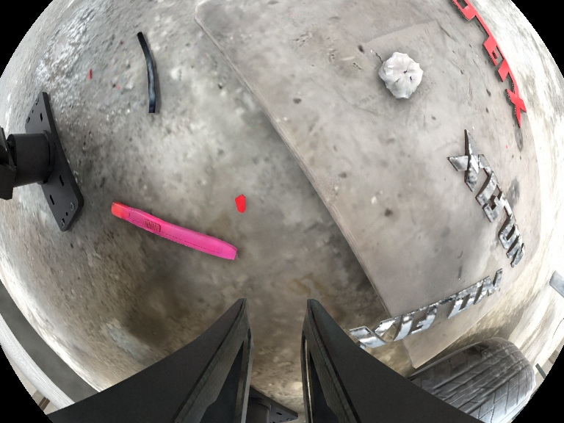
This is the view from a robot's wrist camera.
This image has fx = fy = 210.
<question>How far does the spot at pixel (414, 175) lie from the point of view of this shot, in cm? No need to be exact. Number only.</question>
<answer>13</answer>
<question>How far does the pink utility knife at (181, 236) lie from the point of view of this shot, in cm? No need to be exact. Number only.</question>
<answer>18</answer>
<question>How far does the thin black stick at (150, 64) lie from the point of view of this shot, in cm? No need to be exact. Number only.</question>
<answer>14</answer>
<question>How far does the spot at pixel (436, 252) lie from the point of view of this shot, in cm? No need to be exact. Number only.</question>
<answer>15</answer>
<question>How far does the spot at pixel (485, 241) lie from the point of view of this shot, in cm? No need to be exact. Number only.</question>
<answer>15</answer>
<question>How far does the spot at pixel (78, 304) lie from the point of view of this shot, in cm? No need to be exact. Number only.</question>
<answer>21</answer>
